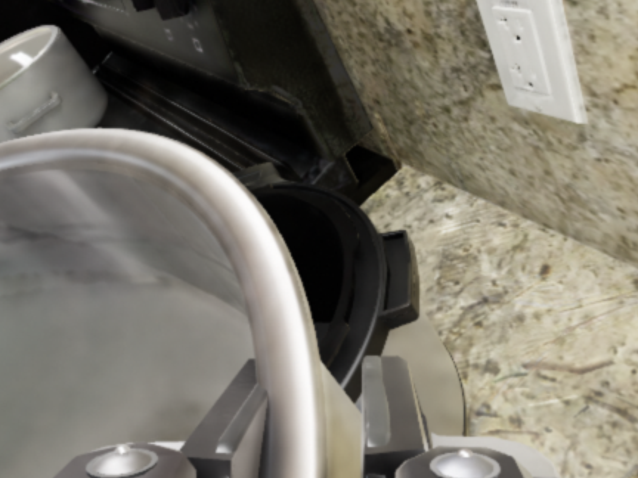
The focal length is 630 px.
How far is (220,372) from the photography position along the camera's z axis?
0.732 feet

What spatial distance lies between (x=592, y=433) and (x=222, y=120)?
1.983ft

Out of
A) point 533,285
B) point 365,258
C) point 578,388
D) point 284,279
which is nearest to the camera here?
point 284,279

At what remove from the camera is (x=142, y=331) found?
0.208 meters

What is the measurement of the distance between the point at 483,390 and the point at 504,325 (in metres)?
0.062

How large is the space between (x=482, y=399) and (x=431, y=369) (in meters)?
0.120

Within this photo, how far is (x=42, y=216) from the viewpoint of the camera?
0.170 metres

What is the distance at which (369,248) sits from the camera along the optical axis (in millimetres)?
374

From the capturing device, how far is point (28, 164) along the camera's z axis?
15.5cm

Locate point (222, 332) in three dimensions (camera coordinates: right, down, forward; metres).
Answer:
(-0.029, 0.029, 0.197)

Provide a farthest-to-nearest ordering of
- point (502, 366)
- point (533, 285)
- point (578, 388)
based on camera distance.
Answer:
1. point (533, 285)
2. point (502, 366)
3. point (578, 388)

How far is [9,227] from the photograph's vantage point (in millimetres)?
174

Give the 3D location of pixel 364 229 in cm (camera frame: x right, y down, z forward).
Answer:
(2.8, -0.6, 38.8)

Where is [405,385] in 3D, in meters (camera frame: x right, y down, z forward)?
(0.011, 0.019, 0.082)

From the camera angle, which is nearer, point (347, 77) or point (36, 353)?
point (36, 353)

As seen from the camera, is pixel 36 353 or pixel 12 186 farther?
pixel 36 353

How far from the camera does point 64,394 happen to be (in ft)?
0.737

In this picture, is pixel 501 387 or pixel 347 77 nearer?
pixel 501 387

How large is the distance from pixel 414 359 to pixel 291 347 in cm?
29.3

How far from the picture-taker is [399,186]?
0.705 metres

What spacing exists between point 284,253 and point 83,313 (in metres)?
0.126

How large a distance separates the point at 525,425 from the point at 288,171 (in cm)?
36.9

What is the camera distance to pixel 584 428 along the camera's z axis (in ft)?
1.425
